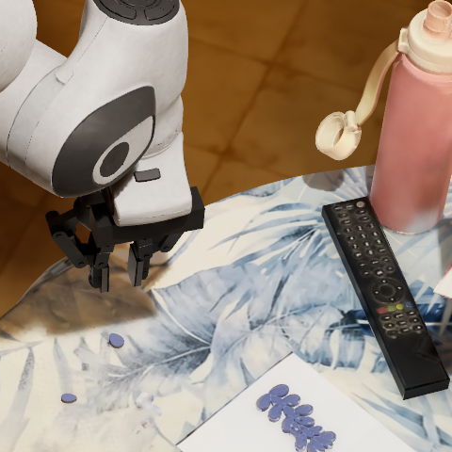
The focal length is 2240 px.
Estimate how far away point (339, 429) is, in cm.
192.3
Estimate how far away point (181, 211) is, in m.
1.792
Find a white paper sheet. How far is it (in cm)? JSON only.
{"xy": [210, 436], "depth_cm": 191.6}
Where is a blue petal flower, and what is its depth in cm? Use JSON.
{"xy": [289, 426], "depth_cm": 191.9}
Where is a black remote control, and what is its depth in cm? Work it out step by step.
Pixel: (379, 259)
Endpoints: (361, 307), (408, 286)
Span in the image = √((408 - 361)² + (307 - 286)²) = 51 px
Physical span ≈ 4.6 cm
Depth = focal length · physical span / span in the image = 2240 · 4.6 / 51 = 202.0 cm
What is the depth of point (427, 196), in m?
2.025
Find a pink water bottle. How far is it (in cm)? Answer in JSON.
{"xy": [420, 105], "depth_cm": 193.5}
